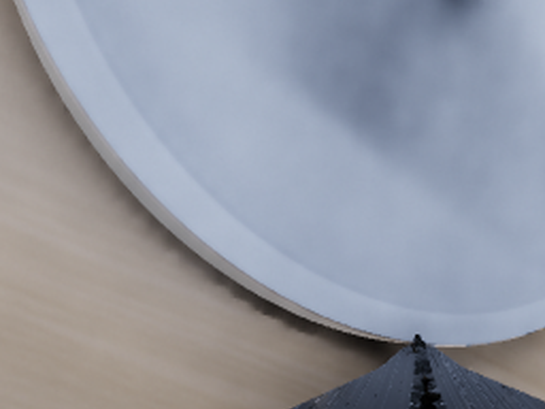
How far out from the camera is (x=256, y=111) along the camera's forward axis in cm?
12.1

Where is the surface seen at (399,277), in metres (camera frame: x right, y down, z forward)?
(0.031, 0.018, 0.124)

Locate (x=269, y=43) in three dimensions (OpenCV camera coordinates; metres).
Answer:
(0.001, -0.035, 0.124)

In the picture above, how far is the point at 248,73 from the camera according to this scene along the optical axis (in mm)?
122

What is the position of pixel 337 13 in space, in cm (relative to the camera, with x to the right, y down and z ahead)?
(1.7, -4.5, 13.0)

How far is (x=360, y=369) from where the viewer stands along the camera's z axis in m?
0.131

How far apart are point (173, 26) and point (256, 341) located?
6.9cm

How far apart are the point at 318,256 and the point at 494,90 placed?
72 millimetres

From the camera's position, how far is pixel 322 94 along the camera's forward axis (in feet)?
0.413

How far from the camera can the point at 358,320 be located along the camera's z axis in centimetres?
11.6

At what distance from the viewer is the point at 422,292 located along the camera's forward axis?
0.125 m

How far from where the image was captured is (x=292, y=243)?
11.7 cm

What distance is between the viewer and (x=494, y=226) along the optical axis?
0.444 ft

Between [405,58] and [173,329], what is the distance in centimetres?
8.6

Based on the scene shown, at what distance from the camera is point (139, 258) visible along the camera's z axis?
0.123m

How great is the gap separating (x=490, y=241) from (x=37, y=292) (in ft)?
0.345
